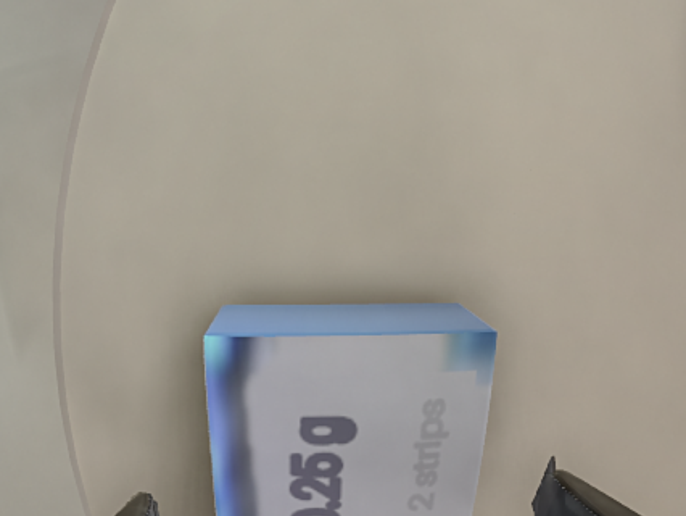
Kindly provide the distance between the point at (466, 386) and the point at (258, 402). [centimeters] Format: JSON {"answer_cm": 3.5}
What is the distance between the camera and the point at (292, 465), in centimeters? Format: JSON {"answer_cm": 8.3}
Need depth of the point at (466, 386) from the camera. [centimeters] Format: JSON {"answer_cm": 8.3}
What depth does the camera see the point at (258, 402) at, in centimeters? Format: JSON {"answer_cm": 8.0}
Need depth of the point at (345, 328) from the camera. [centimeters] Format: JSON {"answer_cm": 8.4}
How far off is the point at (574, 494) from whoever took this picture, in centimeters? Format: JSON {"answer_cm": 8.2}
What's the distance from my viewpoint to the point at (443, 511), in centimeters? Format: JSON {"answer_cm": 8.7}
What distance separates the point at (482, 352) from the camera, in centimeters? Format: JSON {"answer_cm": 8.3}
